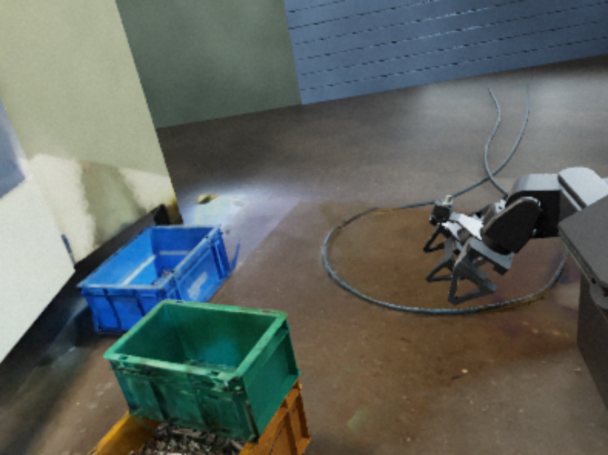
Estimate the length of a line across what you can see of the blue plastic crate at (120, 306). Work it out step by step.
True size ≈ 48.2 cm
Edges: (86, 298), (224, 245)
Size in pixels = √((224 - 86)² + (298 - 245)²) = 148 px
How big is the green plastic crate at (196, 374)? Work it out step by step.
True size ≈ 36.9 cm
Edges: (108, 359), (296, 380)
Size in pixels = √((296 - 108)² + (380 - 359)²) = 189 px
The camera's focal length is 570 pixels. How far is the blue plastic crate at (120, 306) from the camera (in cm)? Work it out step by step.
Distance from the camera = focal length · true size / size in pixels = 570 · 48.2 / 148 = 185.6 cm
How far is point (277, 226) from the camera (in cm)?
226.9
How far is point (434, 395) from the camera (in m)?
1.287
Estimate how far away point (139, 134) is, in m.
1.928
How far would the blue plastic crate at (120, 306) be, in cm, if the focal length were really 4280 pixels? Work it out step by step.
Distance from the camera = focal length · true size / size in pixels = 4280 · 48.2 / 148 = 1393.9 cm
